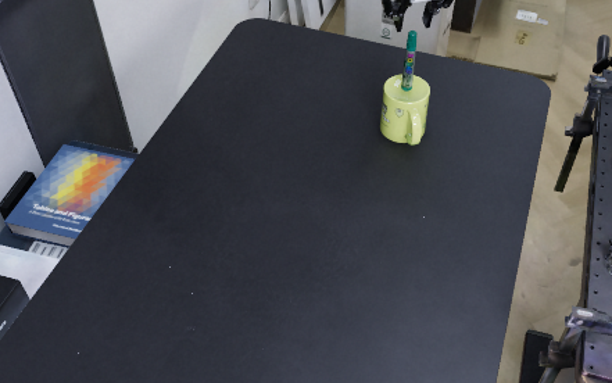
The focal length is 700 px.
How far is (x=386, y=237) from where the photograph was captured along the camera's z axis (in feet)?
3.756

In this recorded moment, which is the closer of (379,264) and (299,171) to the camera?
(379,264)

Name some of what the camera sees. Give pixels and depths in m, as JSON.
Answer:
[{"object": "yellow green mug", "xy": [397, 106], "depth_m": 1.243}]

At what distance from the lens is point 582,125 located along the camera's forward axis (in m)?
1.265

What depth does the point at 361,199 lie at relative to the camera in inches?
47.47

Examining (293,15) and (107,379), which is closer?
(107,379)

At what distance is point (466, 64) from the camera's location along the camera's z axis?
4.812 ft

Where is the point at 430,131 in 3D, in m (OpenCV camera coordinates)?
(0.239, -0.115, 1.324)

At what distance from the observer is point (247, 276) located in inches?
43.16

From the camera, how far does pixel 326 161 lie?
127.1 centimetres

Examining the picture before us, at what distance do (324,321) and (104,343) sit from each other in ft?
1.037

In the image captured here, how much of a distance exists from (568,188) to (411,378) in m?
1.491

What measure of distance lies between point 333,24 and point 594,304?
2.133 meters

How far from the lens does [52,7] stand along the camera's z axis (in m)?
1.599

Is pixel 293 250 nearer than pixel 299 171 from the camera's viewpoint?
Yes

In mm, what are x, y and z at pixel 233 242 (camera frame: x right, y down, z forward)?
(-116, 83, 1145)

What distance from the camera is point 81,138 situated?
182.0 centimetres

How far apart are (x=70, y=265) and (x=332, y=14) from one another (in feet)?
6.800
